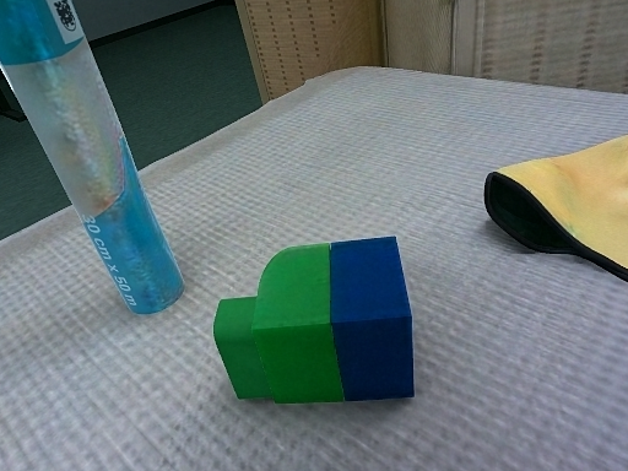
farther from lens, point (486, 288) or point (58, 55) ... Point (486, 288).
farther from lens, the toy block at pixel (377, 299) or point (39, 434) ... Point (39, 434).
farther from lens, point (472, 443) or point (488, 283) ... Point (488, 283).
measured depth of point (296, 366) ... 239 millimetres.
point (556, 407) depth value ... 235 millimetres.
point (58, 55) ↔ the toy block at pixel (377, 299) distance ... 202 millimetres.
